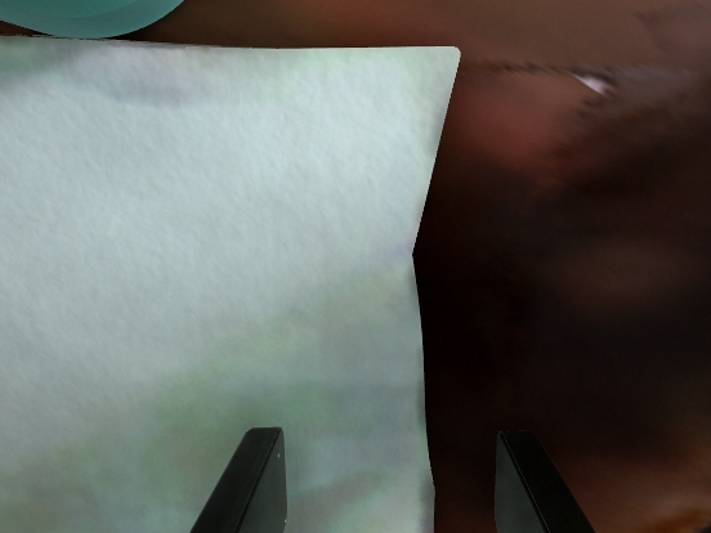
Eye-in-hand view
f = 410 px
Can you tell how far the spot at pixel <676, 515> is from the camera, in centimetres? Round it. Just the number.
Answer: 10
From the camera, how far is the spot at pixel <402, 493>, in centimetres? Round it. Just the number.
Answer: 10
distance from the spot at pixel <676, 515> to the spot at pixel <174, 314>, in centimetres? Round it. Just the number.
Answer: 13
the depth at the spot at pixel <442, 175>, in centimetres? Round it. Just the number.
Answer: 9
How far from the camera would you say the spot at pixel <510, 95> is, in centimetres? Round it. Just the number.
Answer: 8
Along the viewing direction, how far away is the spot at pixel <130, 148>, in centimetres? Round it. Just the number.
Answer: 9
